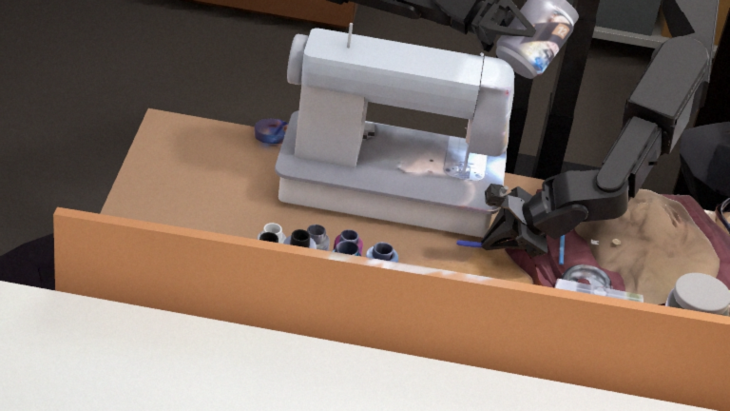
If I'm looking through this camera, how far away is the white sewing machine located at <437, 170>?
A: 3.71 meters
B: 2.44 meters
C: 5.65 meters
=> B: 2.44 meters
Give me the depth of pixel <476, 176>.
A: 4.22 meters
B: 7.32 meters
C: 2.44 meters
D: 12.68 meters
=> C: 2.44 meters
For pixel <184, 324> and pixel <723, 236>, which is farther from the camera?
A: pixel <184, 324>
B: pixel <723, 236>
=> B: pixel <723, 236>
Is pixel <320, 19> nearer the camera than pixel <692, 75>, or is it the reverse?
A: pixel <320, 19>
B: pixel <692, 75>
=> B: pixel <692, 75>
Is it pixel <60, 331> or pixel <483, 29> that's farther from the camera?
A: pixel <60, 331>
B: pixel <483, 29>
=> B: pixel <483, 29>
